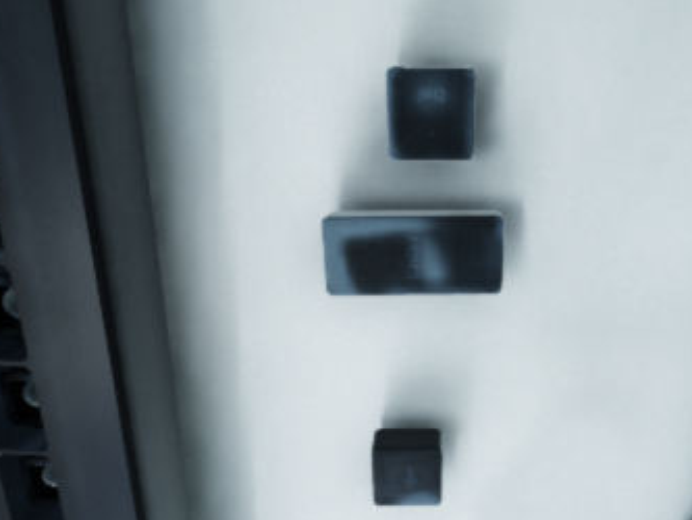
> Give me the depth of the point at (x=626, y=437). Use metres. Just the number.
0.103
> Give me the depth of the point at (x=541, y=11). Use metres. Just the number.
0.088
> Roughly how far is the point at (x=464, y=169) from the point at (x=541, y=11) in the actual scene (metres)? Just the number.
0.032
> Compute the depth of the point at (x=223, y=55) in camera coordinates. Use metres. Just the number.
0.101
